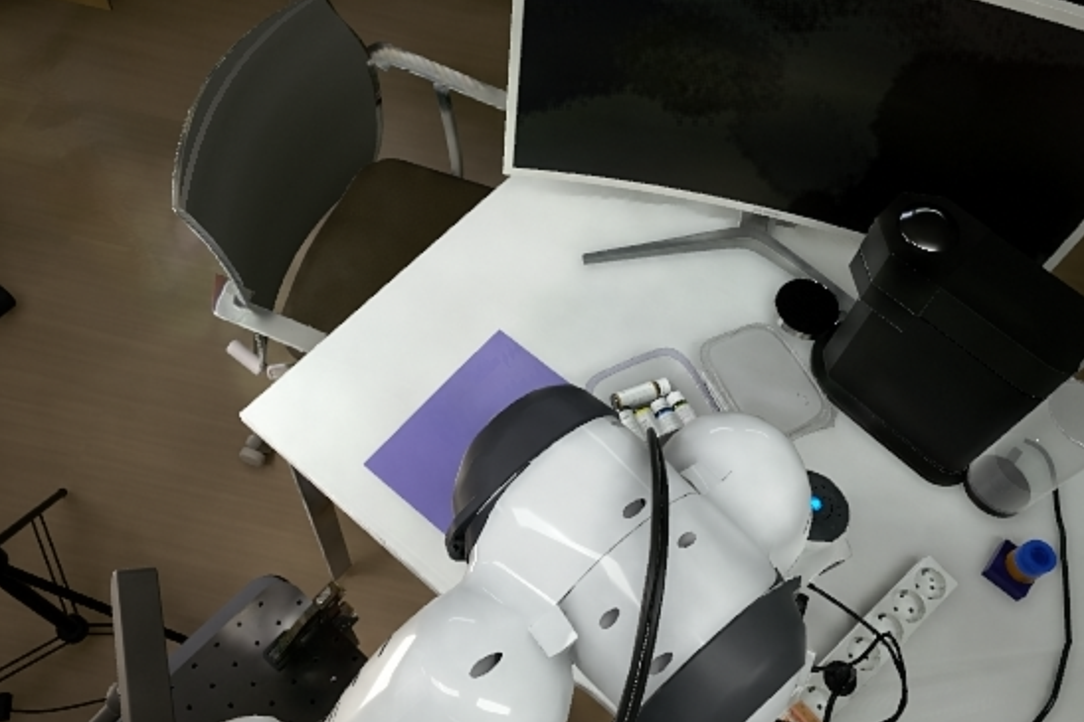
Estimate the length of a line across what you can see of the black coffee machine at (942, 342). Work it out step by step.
Physical span: about 23.3 cm
Edges: (858, 297), (1046, 398)
Span in the image = sqrt((1046 - 858)^2 + (398 - 297)^2) = 213 px
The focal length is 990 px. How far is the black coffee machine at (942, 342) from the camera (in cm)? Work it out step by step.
Depth = focal length * physical span / span in the image = 990 * 23.3 / 213 = 108.3 cm
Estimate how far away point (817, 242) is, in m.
1.474
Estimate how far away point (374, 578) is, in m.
1.896
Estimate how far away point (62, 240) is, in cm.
220.0
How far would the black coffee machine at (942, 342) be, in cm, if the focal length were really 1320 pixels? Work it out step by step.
Depth = focal length * physical span / span in the image = 1320 * 23.3 / 213 = 144.4 cm
